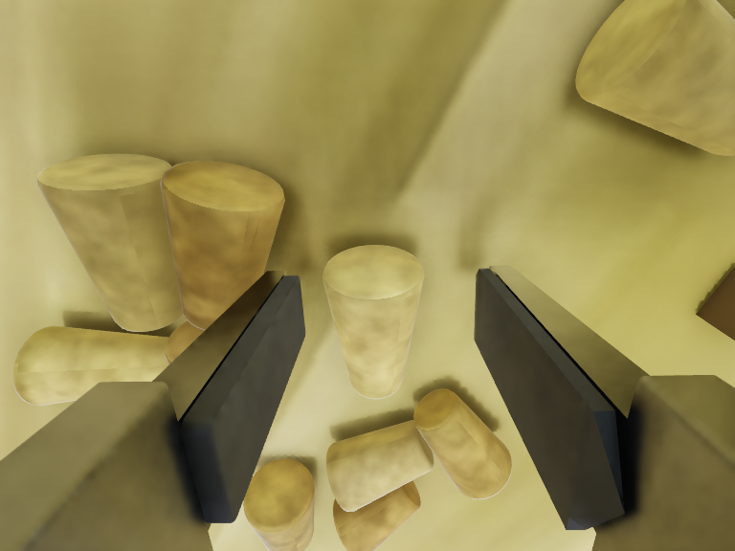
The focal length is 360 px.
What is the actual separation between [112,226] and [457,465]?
4.11 inches

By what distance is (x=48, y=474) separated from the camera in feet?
0.077

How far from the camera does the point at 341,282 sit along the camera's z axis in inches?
3.00

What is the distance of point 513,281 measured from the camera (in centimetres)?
6.5

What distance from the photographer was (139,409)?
0.029m

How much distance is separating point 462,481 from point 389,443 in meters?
0.024

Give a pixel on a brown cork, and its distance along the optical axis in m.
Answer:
(443, 431), 0.100 m

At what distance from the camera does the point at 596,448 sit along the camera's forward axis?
34 millimetres

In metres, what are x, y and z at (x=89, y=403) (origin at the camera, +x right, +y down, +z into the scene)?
(-0.023, 0.011, 0.030)

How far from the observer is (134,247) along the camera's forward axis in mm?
72

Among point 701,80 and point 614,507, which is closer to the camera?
point 614,507

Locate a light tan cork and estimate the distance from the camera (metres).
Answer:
[383,338], 0.079 metres

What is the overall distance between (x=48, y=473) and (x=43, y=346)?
0.091 metres

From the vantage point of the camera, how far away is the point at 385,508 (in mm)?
122

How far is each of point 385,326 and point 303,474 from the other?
0.081m

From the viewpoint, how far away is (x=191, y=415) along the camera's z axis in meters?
0.036

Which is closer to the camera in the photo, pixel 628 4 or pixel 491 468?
pixel 628 4

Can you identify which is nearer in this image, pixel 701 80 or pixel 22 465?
pixel 22 465

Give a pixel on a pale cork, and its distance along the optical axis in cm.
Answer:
(371, 471), 10.8 cm

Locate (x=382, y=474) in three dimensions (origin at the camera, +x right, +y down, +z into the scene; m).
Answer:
(0.004, 0.060, 0.108)
